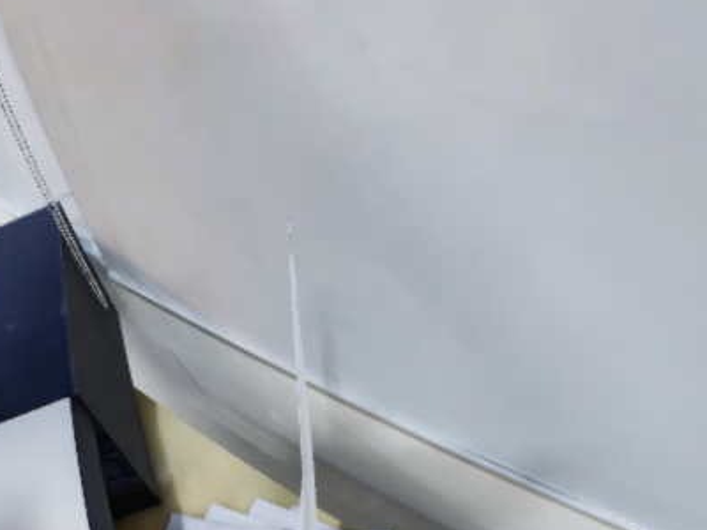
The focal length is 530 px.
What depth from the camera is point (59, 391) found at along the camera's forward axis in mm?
443

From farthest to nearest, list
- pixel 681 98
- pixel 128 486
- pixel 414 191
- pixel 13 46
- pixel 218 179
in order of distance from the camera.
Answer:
pixel 128 486, pixel 13 46, pixel 218 179, pixel 414 191, pixel 681 98

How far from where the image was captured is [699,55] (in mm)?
181

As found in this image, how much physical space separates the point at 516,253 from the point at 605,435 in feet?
0.552

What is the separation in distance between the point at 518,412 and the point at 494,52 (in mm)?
276

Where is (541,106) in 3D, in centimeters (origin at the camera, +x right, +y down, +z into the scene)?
(9.2, -7.6, 24.0)

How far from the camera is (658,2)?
177mm

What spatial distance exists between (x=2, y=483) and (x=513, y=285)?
0.491m

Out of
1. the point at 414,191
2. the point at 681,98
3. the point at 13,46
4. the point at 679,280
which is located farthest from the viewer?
the point at 13,46

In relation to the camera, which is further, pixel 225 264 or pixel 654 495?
pixel 225 264

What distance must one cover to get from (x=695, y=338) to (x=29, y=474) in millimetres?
556

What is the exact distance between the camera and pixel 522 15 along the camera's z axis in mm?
215

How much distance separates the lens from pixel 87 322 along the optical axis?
0.613m

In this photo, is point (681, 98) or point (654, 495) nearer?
point (681, 98)

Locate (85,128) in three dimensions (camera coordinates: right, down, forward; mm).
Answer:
(-268, -142, 481)

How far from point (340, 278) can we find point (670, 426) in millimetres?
271

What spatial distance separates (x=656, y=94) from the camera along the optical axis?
0.203m

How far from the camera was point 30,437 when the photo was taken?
45.2 cm

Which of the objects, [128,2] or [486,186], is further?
[128,2]

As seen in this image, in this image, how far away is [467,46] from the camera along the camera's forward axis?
0.790ft

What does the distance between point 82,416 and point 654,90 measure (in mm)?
514

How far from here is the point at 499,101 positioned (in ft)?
0.824

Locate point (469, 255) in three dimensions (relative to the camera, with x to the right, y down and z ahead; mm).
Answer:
(72, -6, 328)
